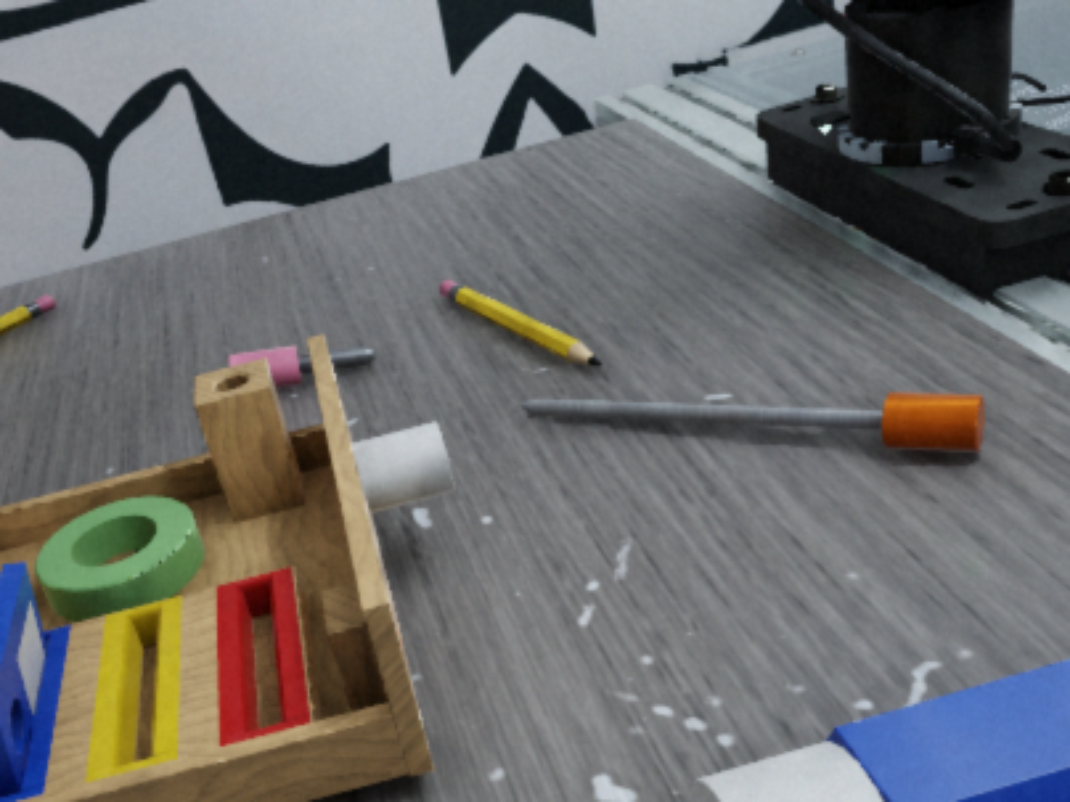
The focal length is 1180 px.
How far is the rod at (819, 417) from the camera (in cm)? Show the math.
Actual size ≈ 15.1 cm
Edge pixels: (522, 405), (984, 424)
Size in the image = √((984 − 522)² + (424 − 405)²) = 462 px
Depth = focal length × actual size ÷ size in the image = 1180 × 15.1 ÷ 462 = 38.6 cm
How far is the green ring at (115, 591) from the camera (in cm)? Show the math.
Actual size ≈ 4.9 cm
Edge pixels: (38, 579), (198, 534)
Size in the image = √((198 − 38)² + (579 − 534)²) = 166 px
Depth = focal length × actual size ÷ size in the image = 1180 × 4.9 ÷ 166 = 34.8 cm
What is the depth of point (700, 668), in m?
0.298
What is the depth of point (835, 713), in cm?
27.6
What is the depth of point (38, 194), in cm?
74.6
